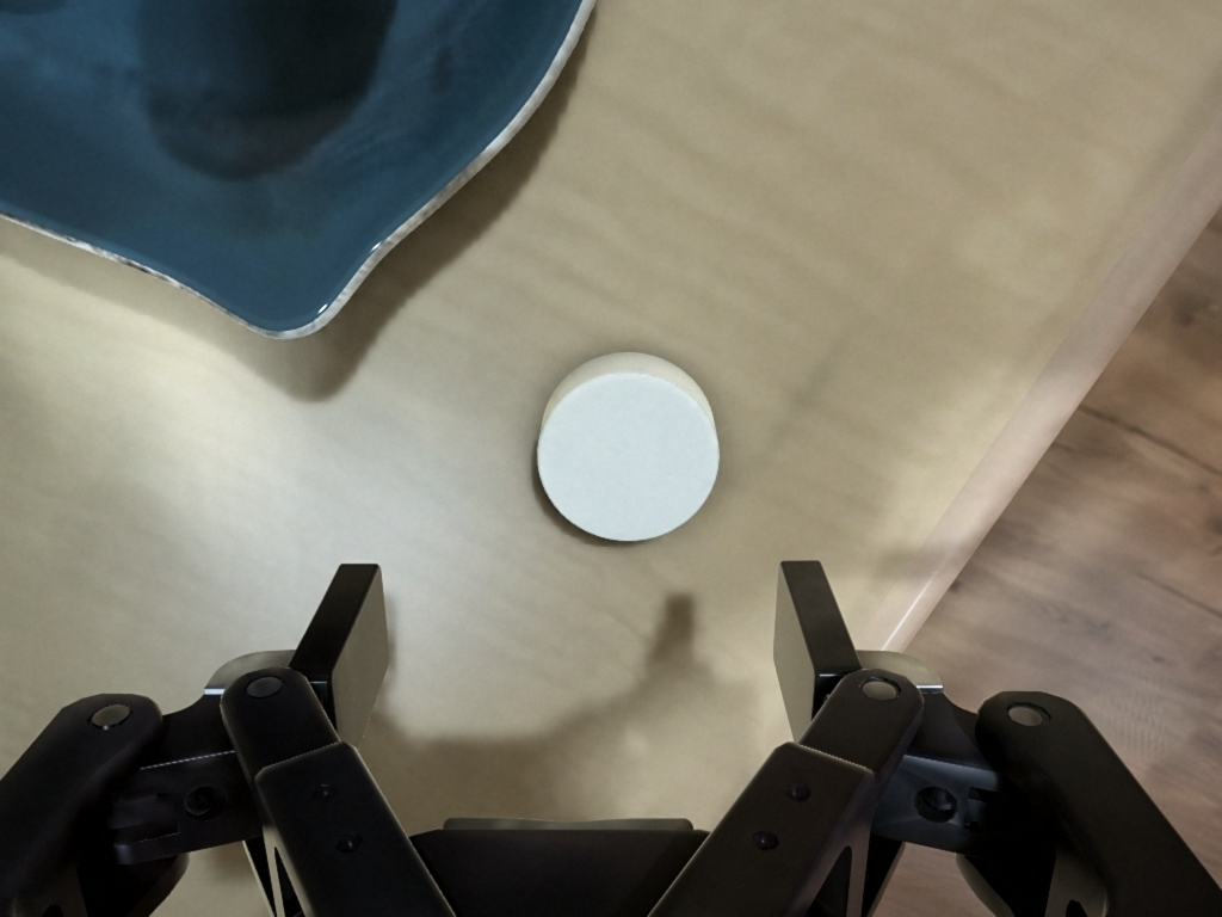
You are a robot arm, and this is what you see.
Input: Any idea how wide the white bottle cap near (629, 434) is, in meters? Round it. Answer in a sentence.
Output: The physical width of the white bottle cap near (629, 434) comes out to 0.04 m.
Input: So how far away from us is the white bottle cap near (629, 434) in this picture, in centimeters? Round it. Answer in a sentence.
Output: The depth of the white bottle cap near (629, 434) is 24 cm.
